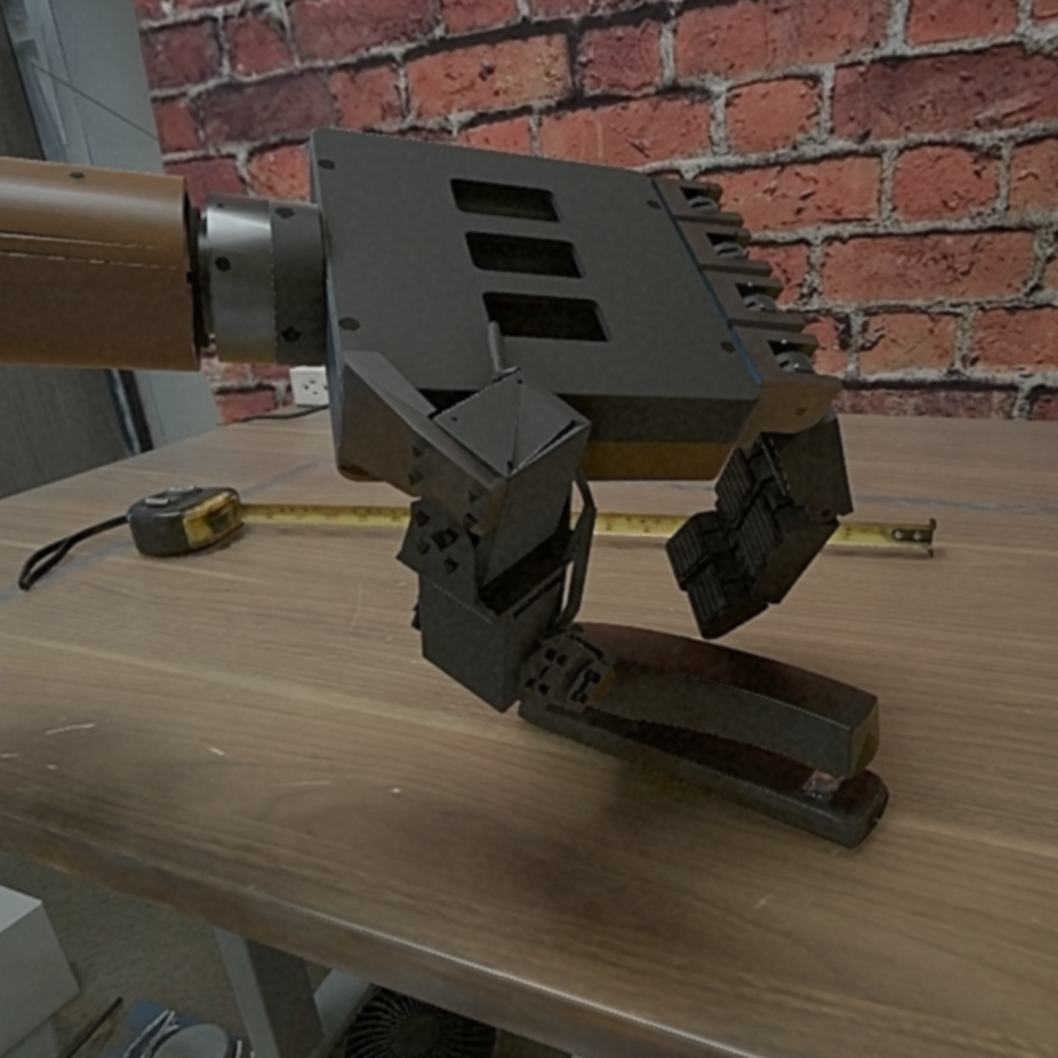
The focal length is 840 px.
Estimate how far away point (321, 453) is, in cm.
83.3
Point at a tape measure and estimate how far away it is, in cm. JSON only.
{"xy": [185, 532], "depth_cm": 58.3}
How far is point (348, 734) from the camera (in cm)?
37.7
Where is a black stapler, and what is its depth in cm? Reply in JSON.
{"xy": [821, 733], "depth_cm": 28.8}
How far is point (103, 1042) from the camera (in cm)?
122.9
